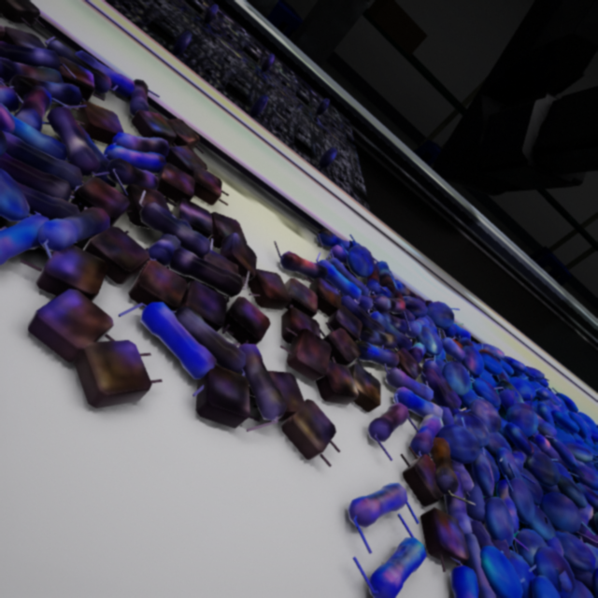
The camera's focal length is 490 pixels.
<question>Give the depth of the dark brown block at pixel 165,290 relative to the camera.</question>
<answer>The dark brown block at pixel 165,290 is at a depth of 3.8 inches.</answer>
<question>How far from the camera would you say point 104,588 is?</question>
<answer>Measured from the camera, point 104,588 is 2.4 inches away.</answer>
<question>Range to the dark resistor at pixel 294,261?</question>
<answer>The image puts the dark resistor at pixel 294,261 at a depth of 5.6 inches.</answer>
